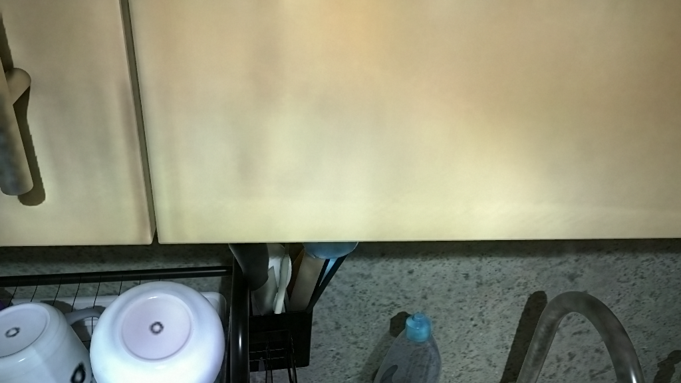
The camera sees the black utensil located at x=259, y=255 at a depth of 19in.
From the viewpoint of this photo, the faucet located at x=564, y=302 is 26in away.
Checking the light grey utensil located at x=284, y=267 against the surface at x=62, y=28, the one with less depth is the surface at x=62, y=28.
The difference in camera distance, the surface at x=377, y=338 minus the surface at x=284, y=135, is 20in.
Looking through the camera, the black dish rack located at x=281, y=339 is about 24in away.
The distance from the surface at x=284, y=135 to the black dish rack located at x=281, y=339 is 16in.
